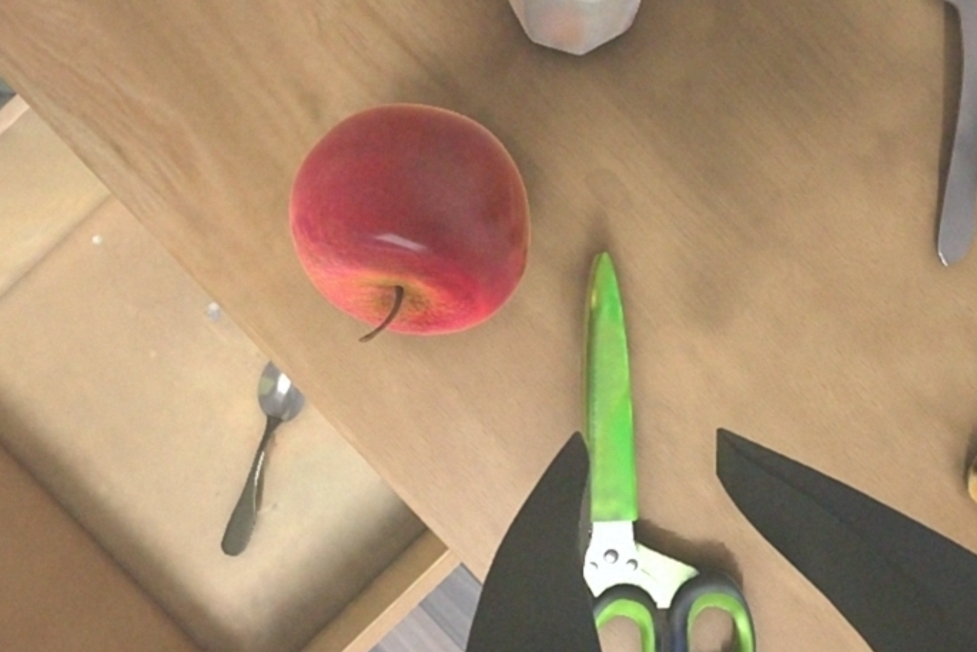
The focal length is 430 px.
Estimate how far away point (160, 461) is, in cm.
38.8
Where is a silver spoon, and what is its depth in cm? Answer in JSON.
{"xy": [281, 403], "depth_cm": 38.6}
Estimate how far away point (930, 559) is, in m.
0.076
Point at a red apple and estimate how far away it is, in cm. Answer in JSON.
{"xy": [420, 213], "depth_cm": 11.4}
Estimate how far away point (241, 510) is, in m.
0.381
